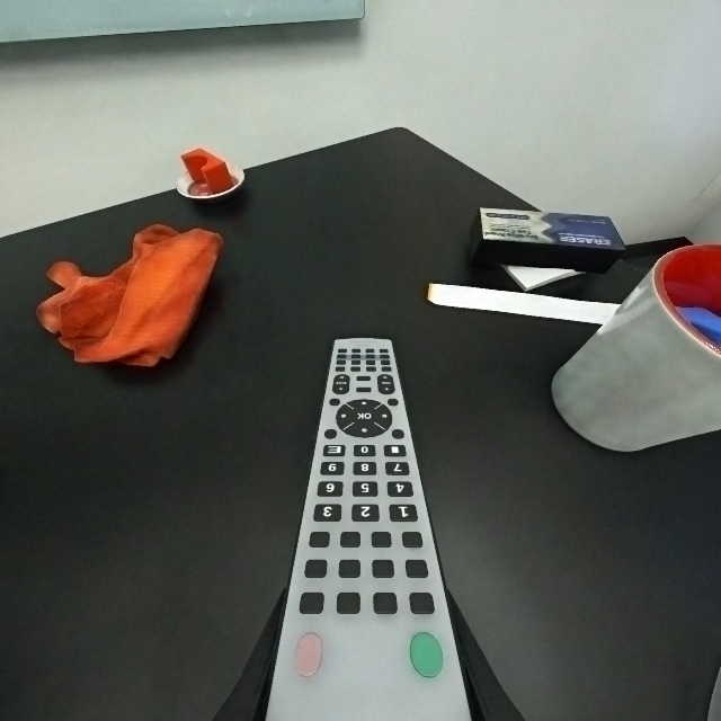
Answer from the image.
What's the range from the camera to the eraser box seen at x=524, y=237? Use centimeters.
The distance from the camera to the eraser box seen at x=524, y=237 is 27.1 centimetres.

depth of the remote control seen at x=383, y=622
Use centimeters.
In this image, the depth of the remote control seen at x=383, y=622 is roughly 7.8 centimetres.

closest to cam between the white mug seen at x=675, y=383 and the orange block seen at x=204, y=170?
Between the white mug seen at x=675, y=383 and the orange block seen at x=204, y=170, the one closer to the camera is the white mug.

How far apart are the orange cloth seen at x=163, y=284 and the remote control seen at x=383, y=622 in real space, point to point? Use centimeters.
The estimated distance from the remote control seen at x=383, y=622 to the orange cloth seen at x=163, y=284 is 28.6 centimetres.

Tell me the depth offset from the point at x=704, y=510 to the point at x=575, y=154. Use centimeters.
The extra depth of the point at x=575, y=154 over the point at x=704, y=510 is 80.0 centimetres.

Give the depth of the orange cloth seen at x=163, y=284 relative to the camera. Use centimeters.
Along the camera's viewing axis, the orange cloth seen at x=163, y=284 is 25.4 centimetres out.

